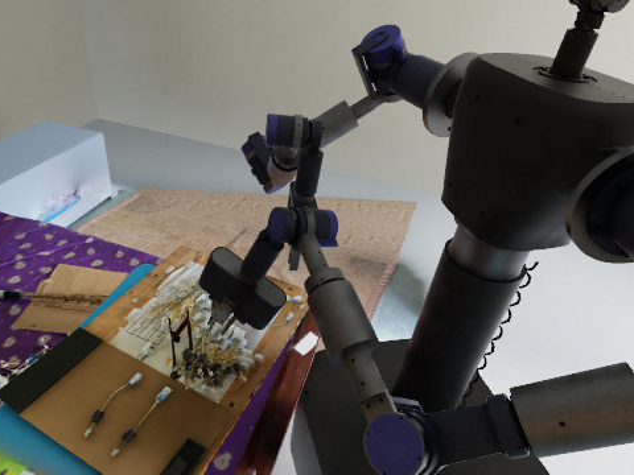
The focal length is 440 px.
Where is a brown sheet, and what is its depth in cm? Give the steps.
Location: (62, 399)
Opposite edges: (83, 460), (138, 359)
Apparent size = sqrt((138 - 83)^2 + (460 - 359)^2) = 115 px
Actual size ≈ 20.8 cm
Distance = focal length * actual size / apparent size = 440 * 20.8 / 115 = 79.6 cm
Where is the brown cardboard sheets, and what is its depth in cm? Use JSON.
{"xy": [91, 276], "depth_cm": 154.1}
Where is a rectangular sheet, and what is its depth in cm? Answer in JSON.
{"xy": [139, 337], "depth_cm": 95.0}
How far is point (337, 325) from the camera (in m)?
0.584
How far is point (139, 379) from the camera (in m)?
0.855
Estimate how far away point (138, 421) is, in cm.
78.9
